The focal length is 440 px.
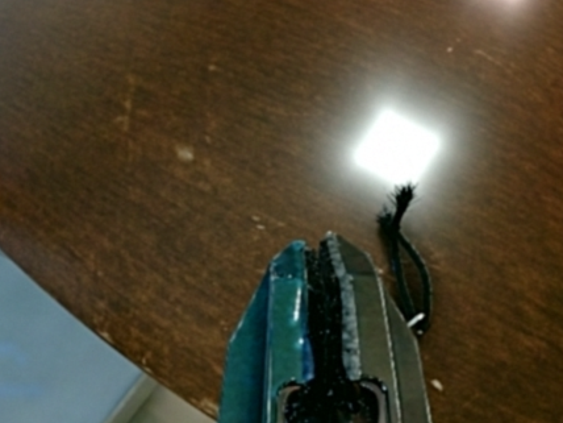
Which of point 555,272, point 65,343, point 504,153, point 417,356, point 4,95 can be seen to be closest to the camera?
point 417,356

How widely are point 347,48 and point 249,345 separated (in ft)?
0.91

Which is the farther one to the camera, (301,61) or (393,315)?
(301,61)

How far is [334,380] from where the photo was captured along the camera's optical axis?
0.229 feet

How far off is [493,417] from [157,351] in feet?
0.65

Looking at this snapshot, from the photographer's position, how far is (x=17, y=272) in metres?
0.39

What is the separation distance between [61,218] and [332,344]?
0.855 ft

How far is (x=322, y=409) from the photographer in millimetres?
68

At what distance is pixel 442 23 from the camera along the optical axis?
314mm

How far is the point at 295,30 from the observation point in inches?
12.66

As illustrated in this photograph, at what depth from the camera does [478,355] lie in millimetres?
224

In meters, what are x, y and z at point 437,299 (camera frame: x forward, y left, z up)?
(0.238, -0.089, -0.051)

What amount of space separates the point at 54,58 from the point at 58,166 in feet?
0.39

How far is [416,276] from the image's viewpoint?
9.64 inches

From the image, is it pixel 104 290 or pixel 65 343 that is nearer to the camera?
pixel 104 290

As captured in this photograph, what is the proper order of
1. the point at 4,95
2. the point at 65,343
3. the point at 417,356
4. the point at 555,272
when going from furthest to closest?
1. the point at 65,343
2. the point at 4,95
3. the point at 555,272
4. the point at 417,356

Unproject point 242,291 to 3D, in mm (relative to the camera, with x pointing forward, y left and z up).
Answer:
(251, 22, -46)

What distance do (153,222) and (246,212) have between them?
61mm

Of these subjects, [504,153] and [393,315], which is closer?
[393,315]

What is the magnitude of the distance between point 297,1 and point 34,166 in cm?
24.8

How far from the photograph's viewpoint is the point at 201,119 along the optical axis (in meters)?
0.30

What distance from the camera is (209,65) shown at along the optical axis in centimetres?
31.6

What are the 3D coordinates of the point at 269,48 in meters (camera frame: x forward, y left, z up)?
(0.317, 0.009, 0.123)
